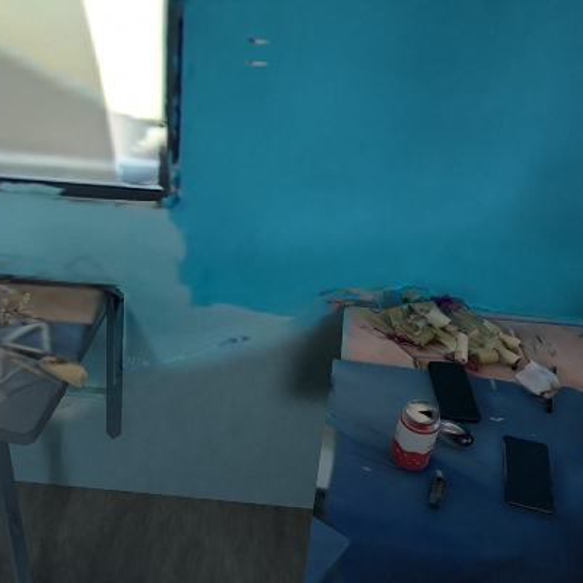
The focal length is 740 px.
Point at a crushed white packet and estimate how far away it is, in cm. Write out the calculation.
Position in the image: (532, 376)
Edge pixels: (523, 368), (554, 394)
Span in the image = √((554 - 523)² + (394 - 368)²) = 40 px
Actual span ≈ 7.8 cm
Distance from the camera = focal length × actual span / span in the image = 740 × 7.8 / 40 = 144.3 cm
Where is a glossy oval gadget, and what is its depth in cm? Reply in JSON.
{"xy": [454, 435], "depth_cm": 130.3}
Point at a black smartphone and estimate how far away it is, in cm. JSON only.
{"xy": [462, 407], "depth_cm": 137.6}
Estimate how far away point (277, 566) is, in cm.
196.8
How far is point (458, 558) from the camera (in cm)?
114.6
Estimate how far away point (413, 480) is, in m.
1.251
